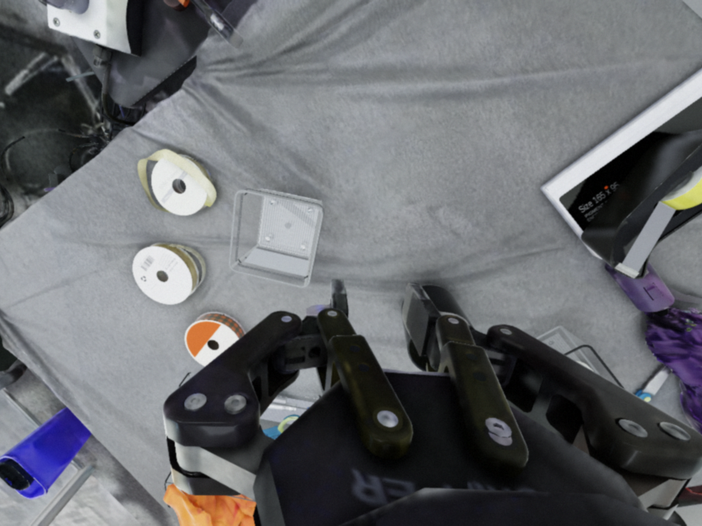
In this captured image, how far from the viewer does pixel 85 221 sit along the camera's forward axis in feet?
1.456

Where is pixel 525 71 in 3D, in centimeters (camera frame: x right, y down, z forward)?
(18.8, -21.2, 36.5)

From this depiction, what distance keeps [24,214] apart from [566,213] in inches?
31.21

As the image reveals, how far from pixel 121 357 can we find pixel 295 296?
376mm

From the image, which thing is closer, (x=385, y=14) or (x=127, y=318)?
(x=385, y=14)

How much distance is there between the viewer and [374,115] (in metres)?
0.385

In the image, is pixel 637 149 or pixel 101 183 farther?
pixel 101 183

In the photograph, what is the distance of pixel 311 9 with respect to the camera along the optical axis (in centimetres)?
33.3

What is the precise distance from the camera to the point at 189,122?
38.8 cm

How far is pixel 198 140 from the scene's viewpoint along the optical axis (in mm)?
398

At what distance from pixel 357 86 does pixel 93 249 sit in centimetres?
48.1

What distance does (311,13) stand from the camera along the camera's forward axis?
1.098 ft

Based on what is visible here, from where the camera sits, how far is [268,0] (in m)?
0.330

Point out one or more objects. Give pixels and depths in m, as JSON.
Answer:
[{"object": "clear empty box", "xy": [263, 231], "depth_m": 0.413}, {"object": "white ribbon spool", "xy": [203, 188], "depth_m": 0.398}, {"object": "tape roll", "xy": [700, 191], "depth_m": 0.331}]

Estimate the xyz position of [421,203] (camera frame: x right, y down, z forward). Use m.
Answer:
(0.089, -0.079, 0.423)

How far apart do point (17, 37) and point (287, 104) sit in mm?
1388

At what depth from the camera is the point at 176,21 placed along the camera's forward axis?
0.350 metres

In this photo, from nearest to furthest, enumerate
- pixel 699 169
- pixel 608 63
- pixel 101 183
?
pixel 699 169 → pixel 608 63 → pixel 101 183
